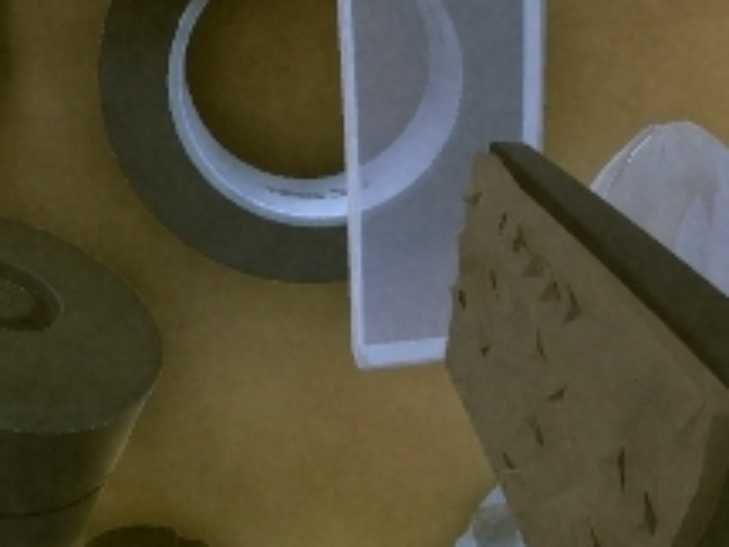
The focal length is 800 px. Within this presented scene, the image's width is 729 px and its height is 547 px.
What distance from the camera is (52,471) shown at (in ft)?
0.34

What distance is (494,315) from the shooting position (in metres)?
0.07

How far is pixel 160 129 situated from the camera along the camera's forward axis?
0.12 m

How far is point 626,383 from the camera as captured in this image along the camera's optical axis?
0.159ft

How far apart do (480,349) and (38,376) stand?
0.206 ft

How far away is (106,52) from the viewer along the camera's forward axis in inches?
4.42

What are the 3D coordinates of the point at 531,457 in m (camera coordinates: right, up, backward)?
(0.014, -0.015, -0.062)

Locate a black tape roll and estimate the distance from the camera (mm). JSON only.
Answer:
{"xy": [153, 123], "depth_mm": 118}

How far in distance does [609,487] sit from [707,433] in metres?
0.01

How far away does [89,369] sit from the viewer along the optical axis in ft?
0.36

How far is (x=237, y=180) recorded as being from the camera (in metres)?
0.13

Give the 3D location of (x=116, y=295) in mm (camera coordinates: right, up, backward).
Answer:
(-43, -4, -133)

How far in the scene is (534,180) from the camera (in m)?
0.07
